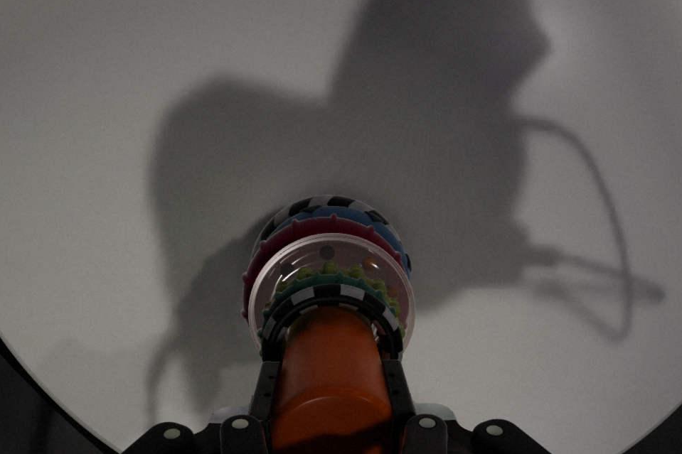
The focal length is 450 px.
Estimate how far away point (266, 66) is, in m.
0.279
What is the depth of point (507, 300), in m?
0.339
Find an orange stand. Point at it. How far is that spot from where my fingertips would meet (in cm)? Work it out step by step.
Where the fingertips would meet: pixel (332, 382), depth ≈ 16.6 cm
Orange stand: pixel (328, 406), depth ≈ 12.5 cm
Ahead = object depth - fingertip depth = 12.5 - 16.6 = -4.1 cm
Right of the fingertips ≈ -0.2 cm
Down from the fingertips ≈ -0.1 cm
Total distance = √(ahead² + right² + down²) = √((-4.1)² + (-0.2)² + (-0.1)²) = 4.1 cm
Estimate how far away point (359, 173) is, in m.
0.306
